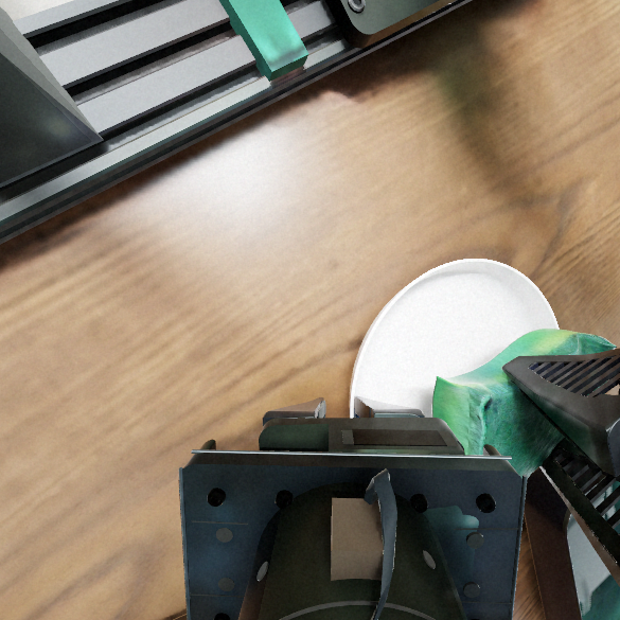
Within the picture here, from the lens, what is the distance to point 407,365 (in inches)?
8.13

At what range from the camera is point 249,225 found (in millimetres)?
172

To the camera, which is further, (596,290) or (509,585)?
(596,290)

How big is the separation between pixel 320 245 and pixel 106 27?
136 millimetres

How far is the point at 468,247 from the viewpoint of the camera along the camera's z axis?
0.715ft

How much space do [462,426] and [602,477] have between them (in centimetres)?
19.1

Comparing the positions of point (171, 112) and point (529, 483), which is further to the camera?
point (529, 483)

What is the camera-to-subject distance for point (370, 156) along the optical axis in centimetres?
18.8

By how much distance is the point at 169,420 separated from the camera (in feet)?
0.560

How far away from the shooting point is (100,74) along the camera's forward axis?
0.130m

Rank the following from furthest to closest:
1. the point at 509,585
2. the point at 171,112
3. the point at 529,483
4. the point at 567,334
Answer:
the point at 529,483, the point at 567,334, the point at 171,112, the point at 509,585

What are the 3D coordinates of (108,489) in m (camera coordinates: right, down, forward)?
(-0.103, 0.092, 0.166)

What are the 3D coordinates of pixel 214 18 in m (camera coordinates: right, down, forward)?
(-0.043, -0.136, 0.138)

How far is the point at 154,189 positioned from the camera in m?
0.157

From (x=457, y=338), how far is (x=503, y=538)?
14.6cm

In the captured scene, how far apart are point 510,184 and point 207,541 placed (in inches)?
11.27

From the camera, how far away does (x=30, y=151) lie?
0.120 meters

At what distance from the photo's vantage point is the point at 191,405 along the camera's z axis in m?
0.173

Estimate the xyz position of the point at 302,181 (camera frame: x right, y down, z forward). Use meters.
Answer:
(-0.003, -0.078, 0.177)

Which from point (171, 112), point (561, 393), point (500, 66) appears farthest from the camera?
point (500, 66)

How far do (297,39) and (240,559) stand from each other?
0.698 feet

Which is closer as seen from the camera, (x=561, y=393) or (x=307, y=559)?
(x=307, y=559)

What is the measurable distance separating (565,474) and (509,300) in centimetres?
12.2
